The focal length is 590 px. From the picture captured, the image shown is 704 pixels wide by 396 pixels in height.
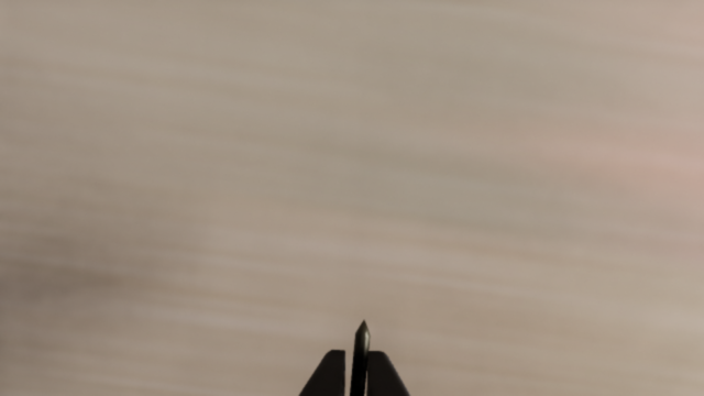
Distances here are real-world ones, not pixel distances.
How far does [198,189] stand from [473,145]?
0.211 feet

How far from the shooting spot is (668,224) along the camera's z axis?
13.8cm

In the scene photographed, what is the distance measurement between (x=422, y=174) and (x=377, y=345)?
0.156ft

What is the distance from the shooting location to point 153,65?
128 millimetres

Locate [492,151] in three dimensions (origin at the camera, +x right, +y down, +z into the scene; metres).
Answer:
(0.032, -0.011, 0.133)

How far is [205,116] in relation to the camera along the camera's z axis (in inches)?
5.18

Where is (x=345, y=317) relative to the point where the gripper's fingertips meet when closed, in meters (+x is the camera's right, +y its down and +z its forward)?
(-0.002, -0.003, 0.039)

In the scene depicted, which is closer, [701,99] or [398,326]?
[701,99]

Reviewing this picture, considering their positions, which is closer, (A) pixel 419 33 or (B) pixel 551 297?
(A) pixel 419 33

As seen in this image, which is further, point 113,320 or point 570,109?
point 113,320

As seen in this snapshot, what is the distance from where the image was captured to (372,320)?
5.85 inches

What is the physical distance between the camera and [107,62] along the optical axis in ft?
0.420

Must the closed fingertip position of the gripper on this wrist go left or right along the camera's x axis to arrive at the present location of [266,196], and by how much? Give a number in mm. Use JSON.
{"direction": "left", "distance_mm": 21}

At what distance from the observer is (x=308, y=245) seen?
142mm

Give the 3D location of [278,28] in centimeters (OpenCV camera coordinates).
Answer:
(-1.6, -3.6, 12.5)

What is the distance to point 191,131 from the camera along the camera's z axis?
133 millimetres

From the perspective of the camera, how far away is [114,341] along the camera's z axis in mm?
153

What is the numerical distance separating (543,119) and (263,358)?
91mm

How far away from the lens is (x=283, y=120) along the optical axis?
132 millimetres

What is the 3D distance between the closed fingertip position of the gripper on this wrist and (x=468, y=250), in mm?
47

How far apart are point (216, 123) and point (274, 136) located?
0.013 m

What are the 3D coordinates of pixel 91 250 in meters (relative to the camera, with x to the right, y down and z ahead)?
(-0.064, 0.013, 0.144)

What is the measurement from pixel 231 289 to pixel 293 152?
3.9 centimetres
